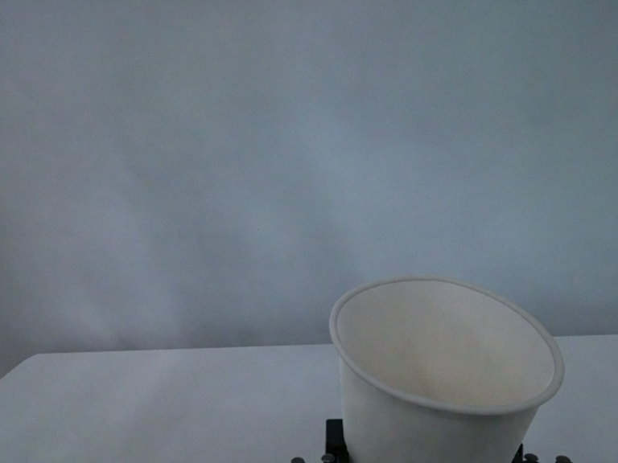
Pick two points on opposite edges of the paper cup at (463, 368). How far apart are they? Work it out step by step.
Actual span ≈ 6.5 cm
Endpoints: (338, 368), (564, 368)
Span in the image = 564 - 338 = 226 px
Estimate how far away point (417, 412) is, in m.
0.129
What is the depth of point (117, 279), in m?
0.685
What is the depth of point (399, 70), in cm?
38.9
